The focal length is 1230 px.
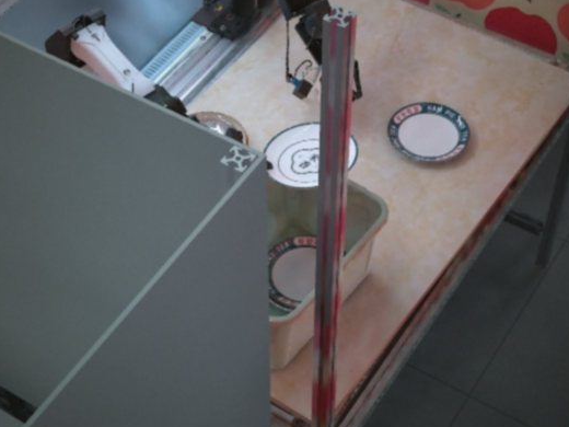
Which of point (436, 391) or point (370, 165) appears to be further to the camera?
point (436, 391)

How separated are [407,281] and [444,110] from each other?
47.5 centimetres

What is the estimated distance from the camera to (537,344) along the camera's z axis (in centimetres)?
325.7

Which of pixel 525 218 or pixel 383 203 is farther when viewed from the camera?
pixel 525 218

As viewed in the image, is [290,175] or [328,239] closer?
[328,239]

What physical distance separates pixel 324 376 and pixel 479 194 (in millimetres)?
756

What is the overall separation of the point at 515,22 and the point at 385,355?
95.5cm

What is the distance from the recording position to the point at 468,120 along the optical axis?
2.725 metres

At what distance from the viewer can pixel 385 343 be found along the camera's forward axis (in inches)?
92.28

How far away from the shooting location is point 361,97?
2771 mm

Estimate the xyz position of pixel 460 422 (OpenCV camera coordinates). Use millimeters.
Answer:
(441, 524, 3104)

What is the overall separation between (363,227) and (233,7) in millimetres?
785

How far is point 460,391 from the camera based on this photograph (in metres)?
3.163

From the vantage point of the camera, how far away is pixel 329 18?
143.4 centimetres

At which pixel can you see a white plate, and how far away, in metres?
(439,142), 2.674 metres

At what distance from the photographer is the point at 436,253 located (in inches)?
97.79

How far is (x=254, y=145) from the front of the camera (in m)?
2.678

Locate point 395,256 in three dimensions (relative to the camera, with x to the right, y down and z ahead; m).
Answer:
(0.223, 0.087, 2.478)
